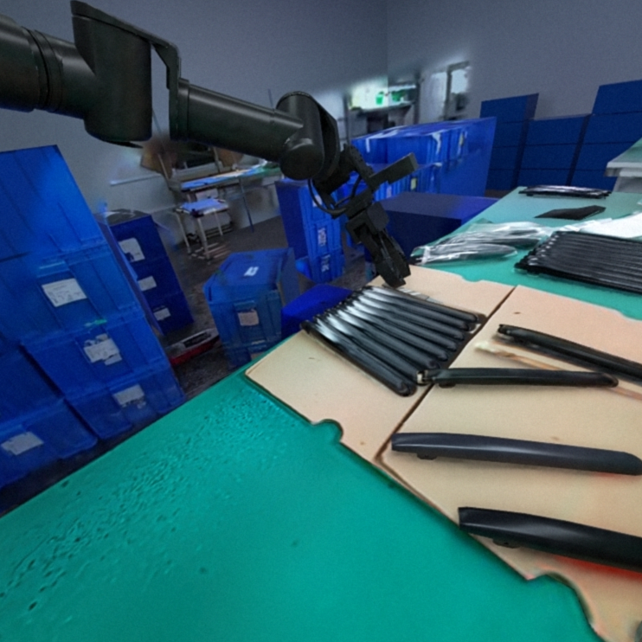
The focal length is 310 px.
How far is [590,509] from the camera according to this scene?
279mm

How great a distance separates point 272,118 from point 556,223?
0.823 metres

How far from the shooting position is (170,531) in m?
0.316

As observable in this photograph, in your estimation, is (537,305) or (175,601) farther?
(537,305)

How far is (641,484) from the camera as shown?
11.45 inches

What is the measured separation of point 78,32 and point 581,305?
0.786m

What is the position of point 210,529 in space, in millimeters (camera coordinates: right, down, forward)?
(-110, 209, 312)

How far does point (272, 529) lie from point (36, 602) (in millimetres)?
214

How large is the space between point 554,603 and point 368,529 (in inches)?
5.74

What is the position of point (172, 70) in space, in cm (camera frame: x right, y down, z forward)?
(-18.9, -32.0, 39.9)

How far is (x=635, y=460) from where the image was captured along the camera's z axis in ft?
0.983

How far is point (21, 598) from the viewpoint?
11.23 inches

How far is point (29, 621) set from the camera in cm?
27.0

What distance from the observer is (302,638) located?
0.238 m

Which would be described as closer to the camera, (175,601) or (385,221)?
(175,601)

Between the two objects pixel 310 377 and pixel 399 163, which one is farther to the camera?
pixel 399 163

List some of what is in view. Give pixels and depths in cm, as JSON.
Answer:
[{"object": "cardboard sheet", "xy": [357, 413], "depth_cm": 40.4}]

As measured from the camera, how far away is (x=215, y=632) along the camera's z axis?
0.248m
